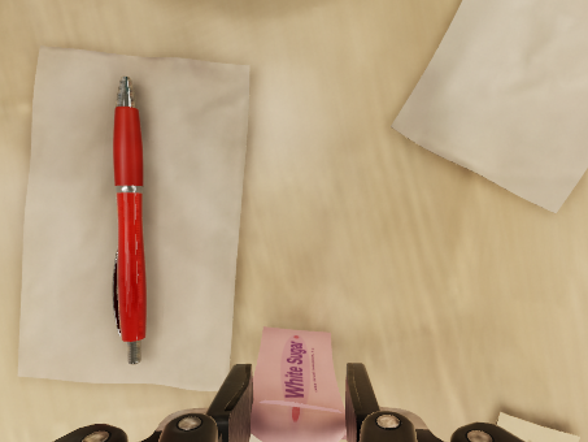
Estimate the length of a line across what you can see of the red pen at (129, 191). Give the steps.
Actual span ≈ 13.7 cm
Edges: (129, 78), (129, 364)
Span in the image = 364 - 78 = 286 px
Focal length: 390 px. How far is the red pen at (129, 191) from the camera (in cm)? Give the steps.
Distance = focal length * actual span / span in the image = 390 * 13.7 / 286 = 18.7 cm
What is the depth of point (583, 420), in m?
0.207
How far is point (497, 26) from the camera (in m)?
0.196
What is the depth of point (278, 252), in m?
0.201
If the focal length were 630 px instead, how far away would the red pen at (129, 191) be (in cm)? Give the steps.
Distance = focal length * actual span / span in the image = 630 * 13.7 / 286 = 30.2 cm
